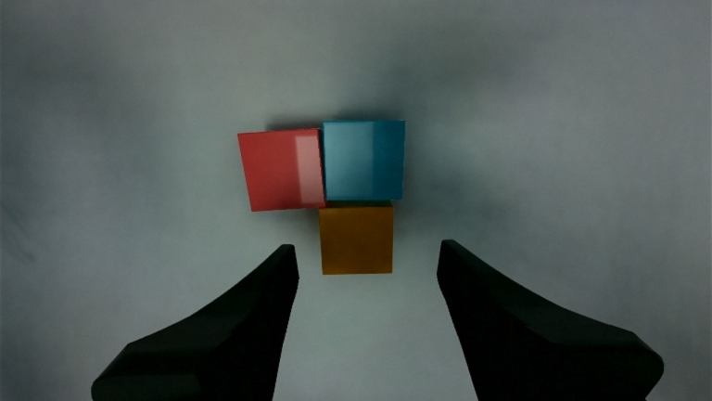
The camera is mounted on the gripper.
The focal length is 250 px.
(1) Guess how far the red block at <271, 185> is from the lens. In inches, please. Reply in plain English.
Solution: Around 5.1 in.
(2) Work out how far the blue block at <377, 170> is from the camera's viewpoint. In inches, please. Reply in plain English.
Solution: The depth is 5.1 in.
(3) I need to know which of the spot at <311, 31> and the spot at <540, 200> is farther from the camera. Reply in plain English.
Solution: The farther one is the spot at <540, 200>.
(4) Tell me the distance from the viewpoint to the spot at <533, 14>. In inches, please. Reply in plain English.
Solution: It's about 5.8 in away.
